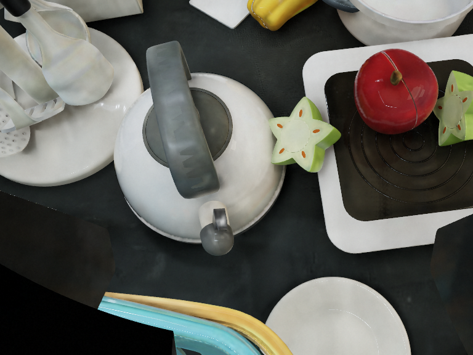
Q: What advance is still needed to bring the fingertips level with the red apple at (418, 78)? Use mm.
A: 204
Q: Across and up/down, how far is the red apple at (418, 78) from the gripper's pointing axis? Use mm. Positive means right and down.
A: (85, 24)
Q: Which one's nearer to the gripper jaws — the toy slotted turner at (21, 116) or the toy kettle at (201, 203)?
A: toy kettle
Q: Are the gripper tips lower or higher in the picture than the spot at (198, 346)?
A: higher
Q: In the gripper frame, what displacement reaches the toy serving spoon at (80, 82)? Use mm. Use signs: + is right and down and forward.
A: (-142, 41, 251)
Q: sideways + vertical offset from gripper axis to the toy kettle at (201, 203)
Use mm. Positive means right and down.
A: (-49, 96)
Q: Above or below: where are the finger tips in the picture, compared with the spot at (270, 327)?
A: above
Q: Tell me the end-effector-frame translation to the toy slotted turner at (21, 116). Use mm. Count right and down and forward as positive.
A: (-166, 49, 206)
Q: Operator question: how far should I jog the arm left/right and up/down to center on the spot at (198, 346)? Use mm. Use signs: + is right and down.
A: (-38, 115)
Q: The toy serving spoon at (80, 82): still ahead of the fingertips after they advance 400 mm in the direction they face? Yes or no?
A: no
